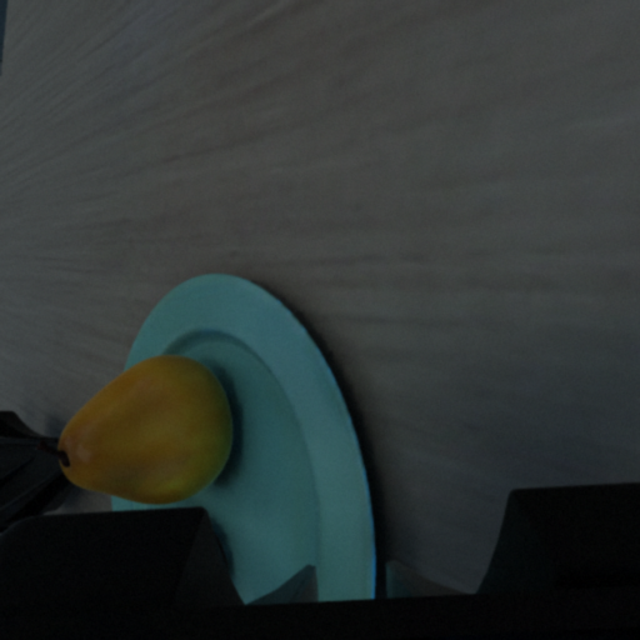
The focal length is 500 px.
Projected onto the approach axis, the distance from the fingertips to the yellow pear comes to 8.2 cm.
The distance from the camera to point 445,266 is 19.1 cm.
The yellow pear lies to the gripper's left.
